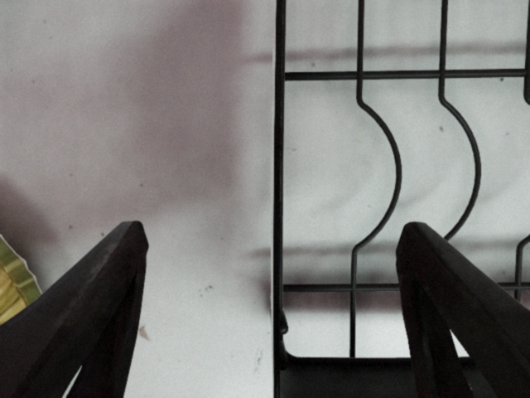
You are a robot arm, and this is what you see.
Can you confirm the jaws are lined up with the surface at [324, 152] to within 2 cm? Answer in JSON.
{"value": false}

What is the current distance between the fingertips and the surface at [94, 185]? (in cm) Answer in JSON.
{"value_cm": 12}

so is the surface at [30, 140] left of the tool tip or what
Answer in JSON.
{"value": true}

